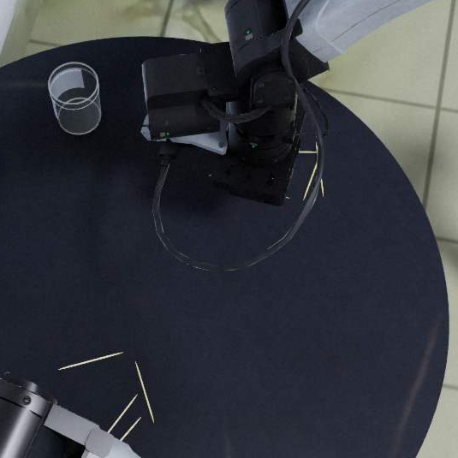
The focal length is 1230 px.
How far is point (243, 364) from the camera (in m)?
1.139
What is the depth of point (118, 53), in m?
1.298
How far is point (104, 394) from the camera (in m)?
1.128
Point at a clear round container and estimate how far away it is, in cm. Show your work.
Position in the image: (68, 91)
Endpoints: (70, 62), (80, 134)
Size in pixels = √((80 - 70)² + (134 - 62)²) = 73 px
Actual size ≈ 7.5 cm
Depth = focal length × actual size / size in pixels = 1230 × 7.5 / 73 = 126.4 cm
